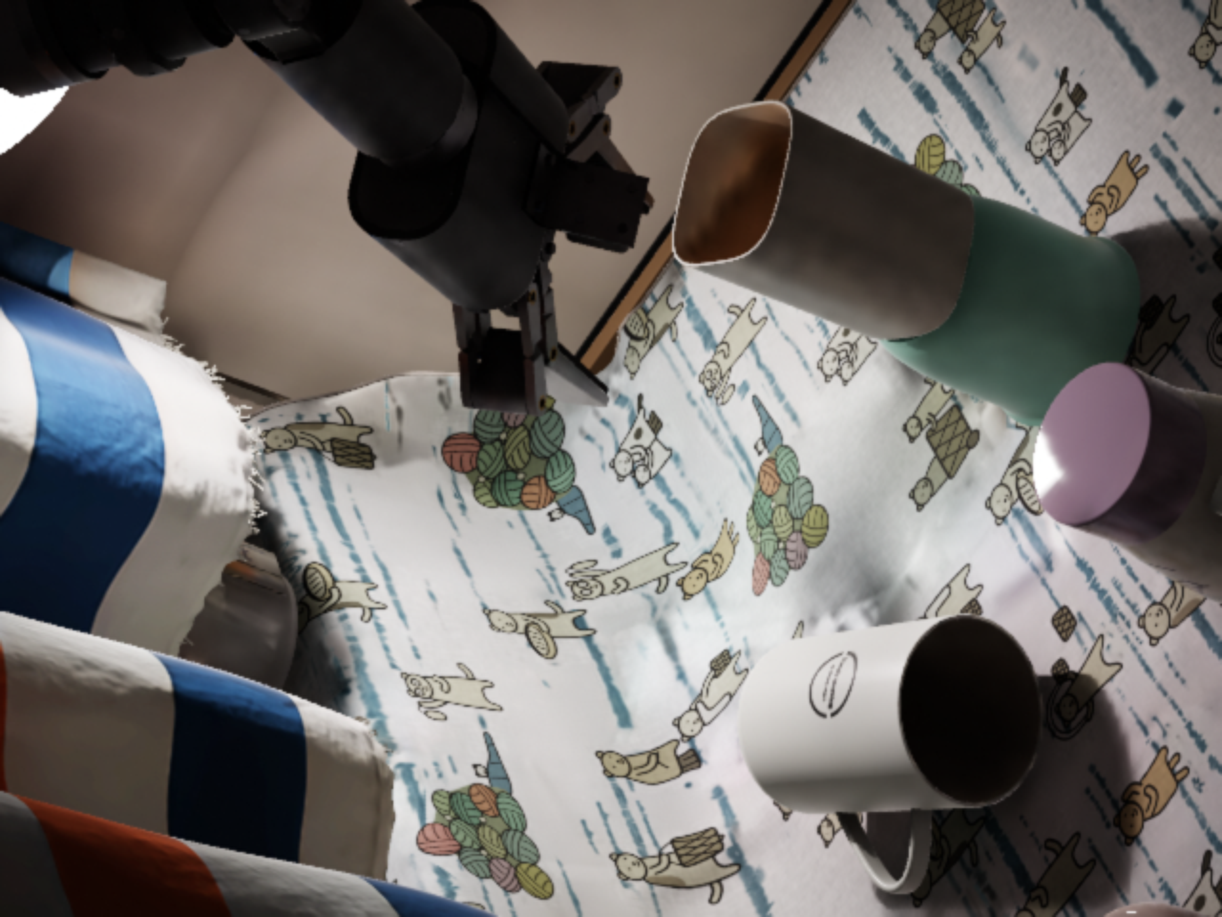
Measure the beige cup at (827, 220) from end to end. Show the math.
Real size ≈ 12.3 cm
Endpoints: (687, 166), (963, 273)
Apparent size = √((963 - 687)² + (273 - 166)²) = 296 px
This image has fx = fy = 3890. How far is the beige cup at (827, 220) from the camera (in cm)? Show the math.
Distance from the camera = focal length × real size / apparent size = 3890 × 12.3 / 296 = 161.6 cm
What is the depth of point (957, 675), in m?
1.663
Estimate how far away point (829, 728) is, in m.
1.619
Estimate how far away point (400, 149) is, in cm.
133.9
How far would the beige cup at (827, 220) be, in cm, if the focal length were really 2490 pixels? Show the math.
Distance from the camera = focal length × real size / apparent size = 2490 × 12.3 / 296 = 103.5 cm
